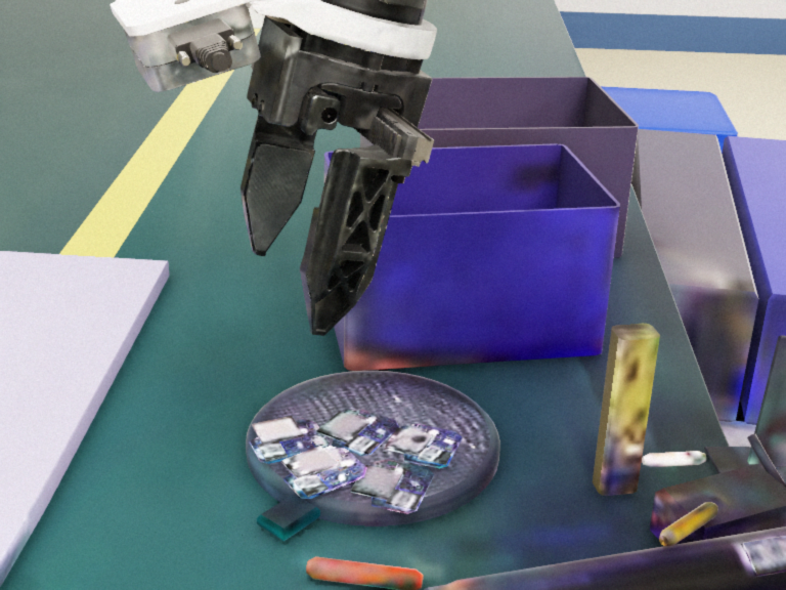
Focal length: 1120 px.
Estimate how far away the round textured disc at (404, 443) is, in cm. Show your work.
Physical size ≈ 12.1 cm
Opposite edges: (248, 465), (497, 431)
Size in the image = √((497 − 248)² + (465 − 431)²) = 251 px
Depth = focal length × physical size ÷ size in the image = 1120 × 12.1 ÷ 251 = 54.0 cm
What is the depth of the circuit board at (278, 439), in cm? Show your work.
Physical size ≈ 3.3 cm
Opposite edges: (250, 446), (316, 431)
Size in the image = √((316 − 250)² + (446 − 431)²) = 68 px
Depth = focal length × physical size ÷ size in the image = 1120 × 3.3 ÷ 68 = 54.4 cm
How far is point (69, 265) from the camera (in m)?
0.698
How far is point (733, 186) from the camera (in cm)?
101.1
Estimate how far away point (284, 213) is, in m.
0.503
